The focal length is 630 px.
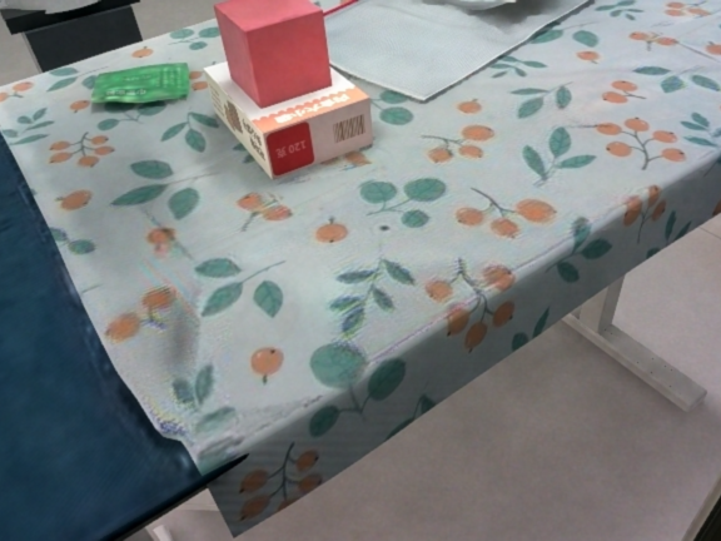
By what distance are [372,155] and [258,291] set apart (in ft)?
0.593

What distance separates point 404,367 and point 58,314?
0.240m

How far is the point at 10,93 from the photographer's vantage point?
698 millimetres

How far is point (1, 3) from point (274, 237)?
64.8 cm

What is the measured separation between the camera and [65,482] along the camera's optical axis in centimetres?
34.1

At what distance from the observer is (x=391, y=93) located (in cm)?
63.2

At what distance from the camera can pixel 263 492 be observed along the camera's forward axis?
374mm

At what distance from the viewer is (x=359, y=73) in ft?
2.177

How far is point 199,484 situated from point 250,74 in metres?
0.325

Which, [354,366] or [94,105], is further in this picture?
[94,105]

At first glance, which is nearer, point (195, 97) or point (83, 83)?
point (195, 97)

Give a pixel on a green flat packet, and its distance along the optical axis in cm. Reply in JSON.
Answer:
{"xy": [152, 89], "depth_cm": 66.2}

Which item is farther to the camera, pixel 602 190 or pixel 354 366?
pixel 602 190

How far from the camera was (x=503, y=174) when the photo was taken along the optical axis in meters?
0.513

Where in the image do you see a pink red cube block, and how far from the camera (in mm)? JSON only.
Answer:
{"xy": [257, 58], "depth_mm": 503}

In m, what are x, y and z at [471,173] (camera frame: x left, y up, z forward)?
(-0.092, 0.080, 0.518)

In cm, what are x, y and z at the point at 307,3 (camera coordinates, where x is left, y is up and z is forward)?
(4.3, 22.0, 51.9)

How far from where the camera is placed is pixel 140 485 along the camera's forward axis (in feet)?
1.102

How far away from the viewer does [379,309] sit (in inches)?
16.20
